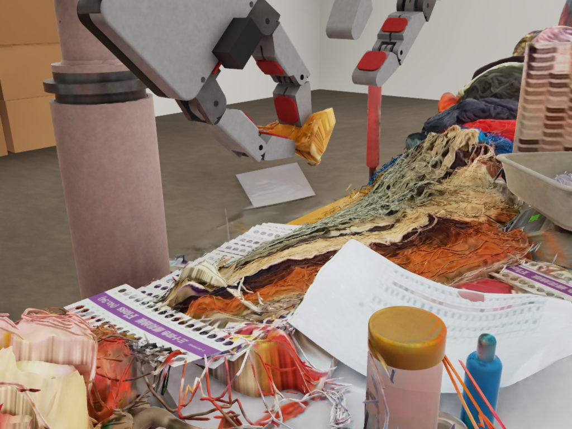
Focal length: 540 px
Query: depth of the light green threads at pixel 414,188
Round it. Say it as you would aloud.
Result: one hundred three centimetres
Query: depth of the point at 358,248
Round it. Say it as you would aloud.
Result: seventy-four centimetres
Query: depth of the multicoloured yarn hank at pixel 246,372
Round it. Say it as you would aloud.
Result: fifty-five centimetres
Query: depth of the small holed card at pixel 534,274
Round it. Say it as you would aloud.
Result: seventy-four centimetres
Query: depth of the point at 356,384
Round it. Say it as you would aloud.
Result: fifty-seven centimetres
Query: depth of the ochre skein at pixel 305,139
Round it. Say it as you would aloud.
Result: fifty-nine centimetres
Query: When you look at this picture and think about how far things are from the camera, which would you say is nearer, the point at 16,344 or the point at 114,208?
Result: the point at 16,344
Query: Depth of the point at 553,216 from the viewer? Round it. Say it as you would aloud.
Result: eighty-one centimetres
